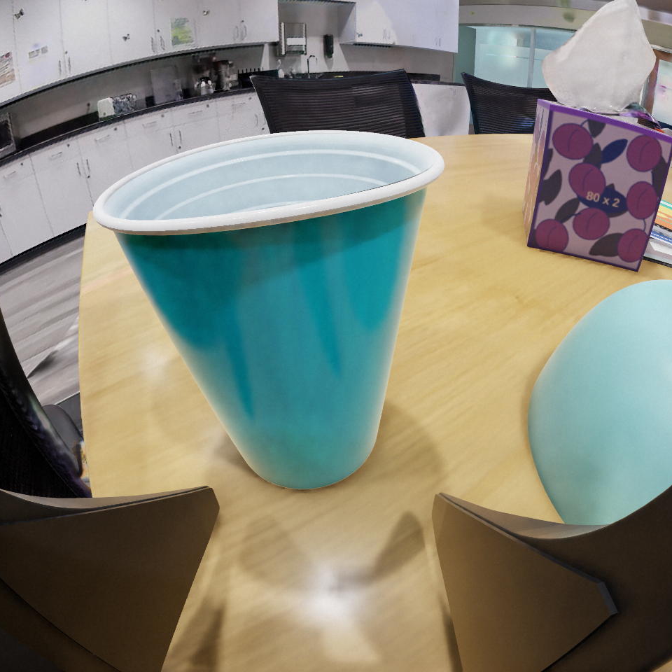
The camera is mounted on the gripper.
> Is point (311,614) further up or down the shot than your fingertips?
Down
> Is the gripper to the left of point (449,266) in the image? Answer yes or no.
Yes
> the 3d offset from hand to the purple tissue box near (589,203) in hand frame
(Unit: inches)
Right: 8 in, up: 3 in, forward: 8 in
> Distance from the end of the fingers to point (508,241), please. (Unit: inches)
11 in
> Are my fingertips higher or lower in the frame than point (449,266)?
Lower
